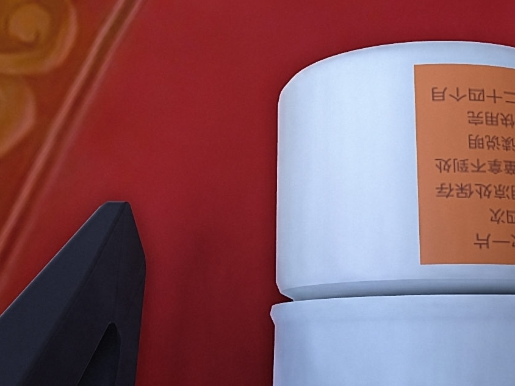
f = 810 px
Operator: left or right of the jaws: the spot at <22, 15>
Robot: Easy: left.
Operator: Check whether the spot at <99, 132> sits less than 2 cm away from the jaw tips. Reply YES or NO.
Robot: NO
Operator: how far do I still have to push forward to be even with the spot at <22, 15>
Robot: Looks like 4.7 cm.
